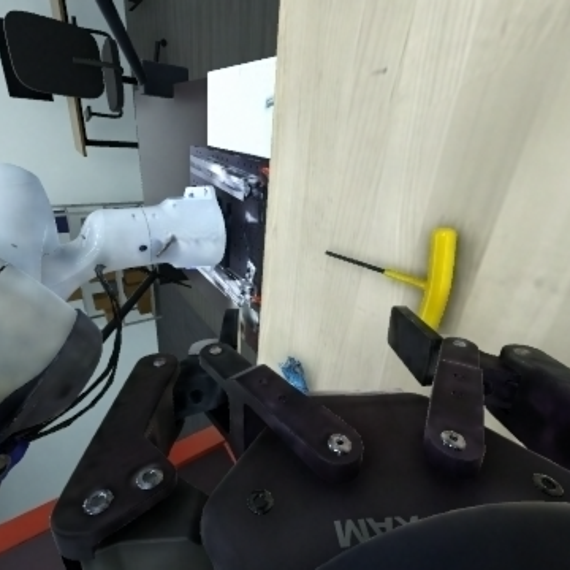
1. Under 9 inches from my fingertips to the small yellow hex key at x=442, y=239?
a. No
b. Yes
b. Yes
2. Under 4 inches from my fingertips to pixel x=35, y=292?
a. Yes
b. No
b. No
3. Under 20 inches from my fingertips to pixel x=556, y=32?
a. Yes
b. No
a. Yes
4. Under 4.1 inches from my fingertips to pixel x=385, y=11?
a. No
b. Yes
a. No
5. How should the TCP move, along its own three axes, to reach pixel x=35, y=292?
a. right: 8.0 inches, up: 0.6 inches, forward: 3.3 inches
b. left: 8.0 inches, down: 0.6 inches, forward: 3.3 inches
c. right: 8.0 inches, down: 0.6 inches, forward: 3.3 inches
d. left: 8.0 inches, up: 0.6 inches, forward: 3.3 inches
b. left: 8.0 inches, down: 0.6 inches, forward: 3.3 inches
